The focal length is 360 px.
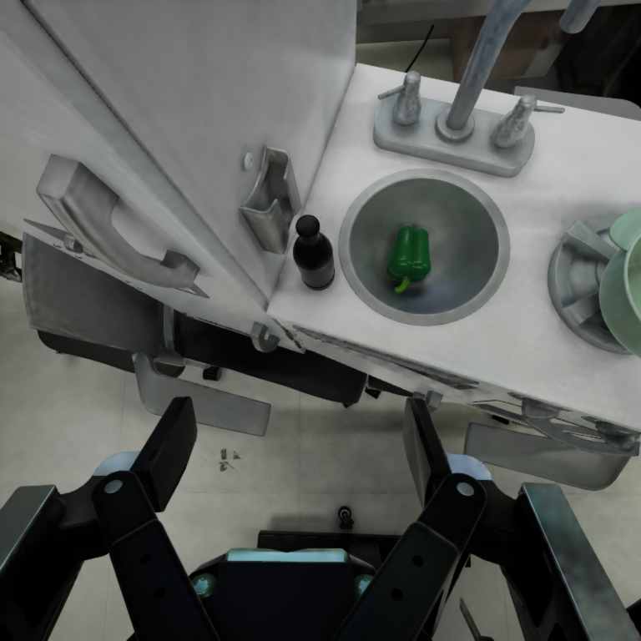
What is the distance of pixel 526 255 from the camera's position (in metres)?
0.348

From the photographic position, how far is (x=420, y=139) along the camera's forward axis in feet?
1.192

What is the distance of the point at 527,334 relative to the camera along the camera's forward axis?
333mm

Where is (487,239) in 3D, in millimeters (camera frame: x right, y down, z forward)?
(170, -82, 368)

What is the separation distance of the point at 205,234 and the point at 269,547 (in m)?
1.107

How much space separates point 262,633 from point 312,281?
0.270 m

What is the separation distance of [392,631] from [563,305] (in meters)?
0.335

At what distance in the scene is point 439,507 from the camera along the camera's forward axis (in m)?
0.097

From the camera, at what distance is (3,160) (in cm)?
17.1

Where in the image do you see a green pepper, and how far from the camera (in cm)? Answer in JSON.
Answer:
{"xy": [415, 251], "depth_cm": 38.2}

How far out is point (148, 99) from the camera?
0.424 ft

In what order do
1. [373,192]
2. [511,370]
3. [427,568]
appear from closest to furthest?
[427,568]
[511,370]
[373,192]

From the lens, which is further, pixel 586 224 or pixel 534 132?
pixel 534 132

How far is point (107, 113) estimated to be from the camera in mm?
117

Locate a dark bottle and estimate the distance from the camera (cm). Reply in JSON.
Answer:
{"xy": [310, 255], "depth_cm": 28.0}

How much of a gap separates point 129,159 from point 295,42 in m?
0.168

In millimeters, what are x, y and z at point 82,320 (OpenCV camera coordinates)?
(-339, 1, 517)

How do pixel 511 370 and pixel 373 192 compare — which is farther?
pixel 373 192

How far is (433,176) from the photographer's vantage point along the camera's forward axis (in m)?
0.369
